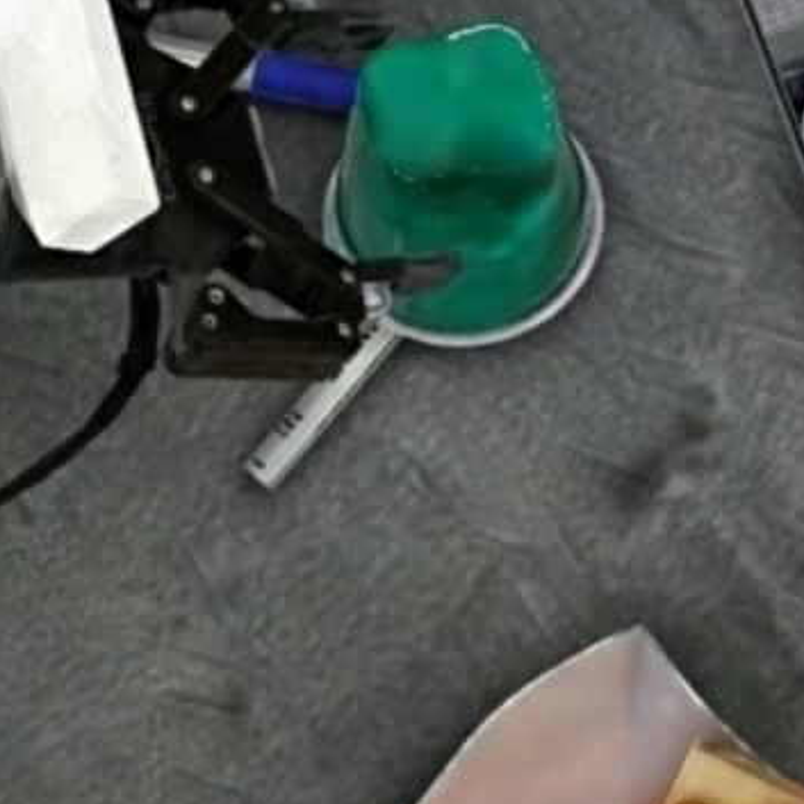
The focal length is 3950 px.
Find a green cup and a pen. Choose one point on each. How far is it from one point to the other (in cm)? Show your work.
Green cup: at (427, 121), depth ~ 133.6 cm
Pen: at (313, 402), depth ~ 142.9 cm
Gap across the image ~ 10.5 cm
Depth gap = 142.9 - 133.6 = 9.3 cm
Distance = sqrt(gap across the image**2 + depth gap**2) = sqrt(10.5**2 + 9.3**2) = 14.0 cm
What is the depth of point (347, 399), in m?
1.433
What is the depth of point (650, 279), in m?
1.442
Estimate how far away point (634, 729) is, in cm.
139.4
